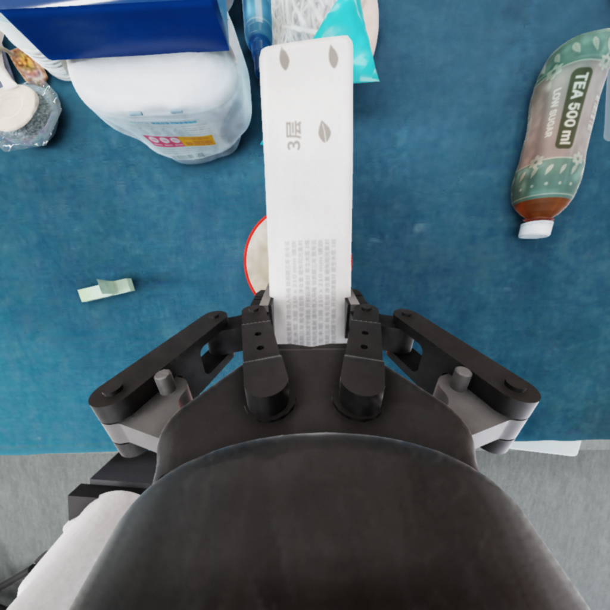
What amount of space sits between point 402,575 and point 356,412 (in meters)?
0.042

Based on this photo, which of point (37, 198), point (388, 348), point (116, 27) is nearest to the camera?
point (388, 348)

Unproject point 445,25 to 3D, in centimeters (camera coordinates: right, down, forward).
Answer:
(18.7, -37.3, 30.2)

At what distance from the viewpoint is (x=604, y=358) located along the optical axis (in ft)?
1.160

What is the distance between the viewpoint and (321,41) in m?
0.112

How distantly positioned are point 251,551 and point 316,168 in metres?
0.138

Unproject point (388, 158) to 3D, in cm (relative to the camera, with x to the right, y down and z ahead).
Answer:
(11.8, -20.8, 32.1)

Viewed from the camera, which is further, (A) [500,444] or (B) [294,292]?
(B) [294,292]

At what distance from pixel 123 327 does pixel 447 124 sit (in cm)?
56.0

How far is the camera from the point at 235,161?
12.71 inches

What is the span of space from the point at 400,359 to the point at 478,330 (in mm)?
326

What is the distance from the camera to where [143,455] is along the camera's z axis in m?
0.441

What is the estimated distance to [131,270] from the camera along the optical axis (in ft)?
1.120

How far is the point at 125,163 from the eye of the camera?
324 millimetres

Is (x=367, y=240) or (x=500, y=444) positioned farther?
(x=367, y=240)

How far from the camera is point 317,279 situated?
128 millimetres

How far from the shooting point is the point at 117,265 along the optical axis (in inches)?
13.41
